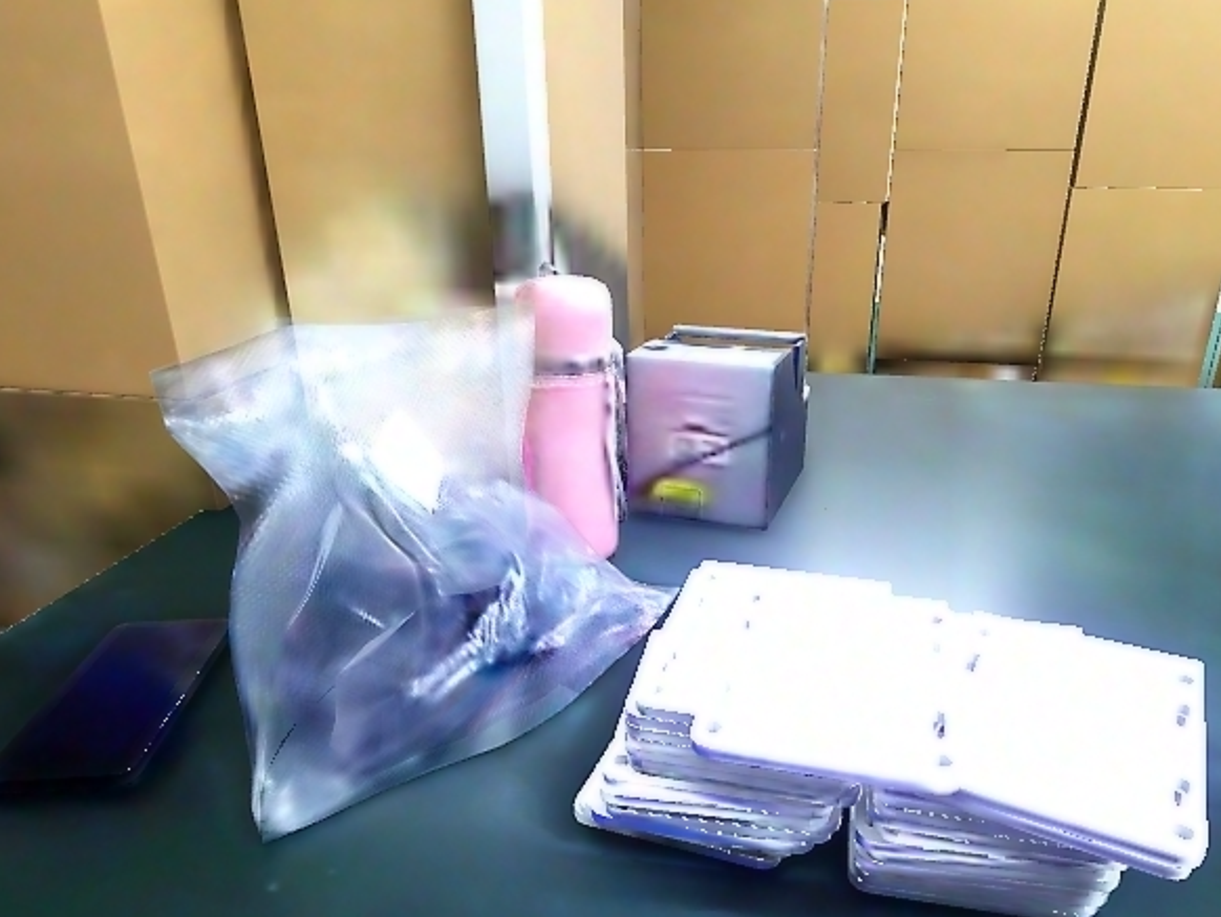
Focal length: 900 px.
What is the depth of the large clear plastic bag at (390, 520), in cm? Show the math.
Physical size: about 24.4 cm
Opposite edges: (307, 319), (485, 750)
Size in the image = sqrt((485 - 307)^2 + (750 - 319)^2) = 466 px
Distance = focal length * physical size / size in the image = 900 * 24.4 / 466 = 47.1 cm
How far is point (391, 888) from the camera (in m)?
0.406
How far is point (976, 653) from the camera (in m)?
0.435
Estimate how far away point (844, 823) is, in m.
0.443
